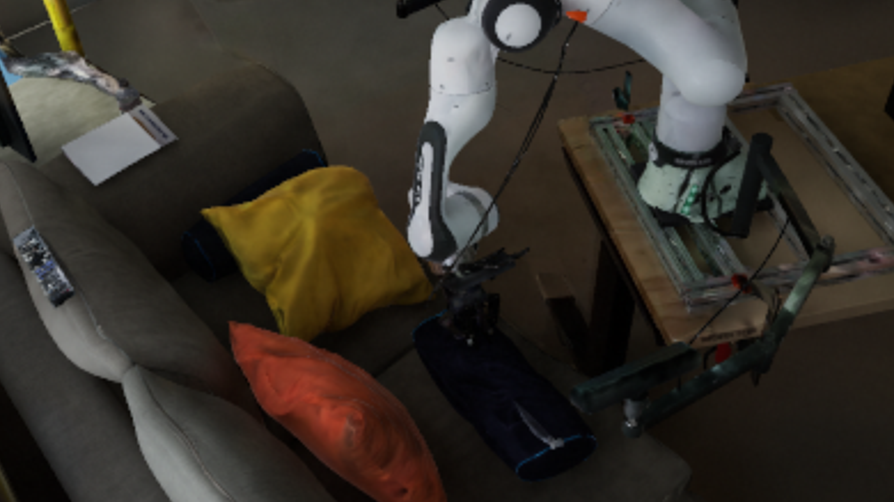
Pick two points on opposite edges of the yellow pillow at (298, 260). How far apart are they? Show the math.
Real size ≈ 35.6 cm
Edges: (247, 280), (394, 225)
Size in pixels = √((394 − 247)² + (280 − 225)²) = 157 px
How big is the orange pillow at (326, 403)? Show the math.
Real size ≈ 50.1 cm
Edges: (229, 325), (446, 499)
Size in pixels = √((446 − 229)² + (499 − 325)²) = 278 px
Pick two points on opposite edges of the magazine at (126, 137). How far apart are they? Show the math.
Real size ≈ 22.6 cm
Edges: (77, 167), (158, 119)
Size in pixels = √((158 − 77)² + (167 − 119)²) = 94 px
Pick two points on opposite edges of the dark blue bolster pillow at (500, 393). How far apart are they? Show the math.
Real size ≈ 39.2 cm
Edges: (428, 318), (570, 467)
Size in pixels = √((570 − 428)² + (467 − 318)²) = 206 px
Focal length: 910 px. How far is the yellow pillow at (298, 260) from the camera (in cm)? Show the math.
Depth = focal length × real size ÷ size in pixels = 910 × 35.6 ÷ 157 = 206.3 cm
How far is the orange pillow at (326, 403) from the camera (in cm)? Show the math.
Depth = focal length × real size ÷ size in pixels = 910 × 50.1 ÷ 278 = 164.0 cm
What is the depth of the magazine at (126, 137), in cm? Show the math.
Depth = focal length × real size ÷ size in pixels = 910 × 22.6 ÷ 94 = 218.8 cm
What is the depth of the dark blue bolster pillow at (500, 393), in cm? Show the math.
Depth = focal length × real size ÷ size in pixels = 910 × 39.2 ÷ 206 = 173.2 cm
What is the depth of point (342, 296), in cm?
193.5
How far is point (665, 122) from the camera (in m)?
1.580
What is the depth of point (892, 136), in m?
1.796
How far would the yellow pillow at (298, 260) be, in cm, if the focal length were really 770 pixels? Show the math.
Depth = focal length × real size ÷ size in pixels = 770 × 35.6 ÷ 157 = 174.6 cm
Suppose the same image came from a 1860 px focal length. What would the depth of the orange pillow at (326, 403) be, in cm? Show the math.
Depth = focal length × real size ÷ size in pixels = 1860 × 50.1 ÷ 278 = 335.2 cm
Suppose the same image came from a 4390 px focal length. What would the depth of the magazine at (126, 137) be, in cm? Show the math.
Depth = focal length × real size ÷ size in pixels = 4390 × 22.6 ÷ 94 = 1055.5 cm
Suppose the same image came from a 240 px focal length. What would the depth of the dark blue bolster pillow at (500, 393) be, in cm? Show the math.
Depth = focal length × real size ÷ size in pixels = 240 × 39.2 ÷ 206 = 45.7 cm
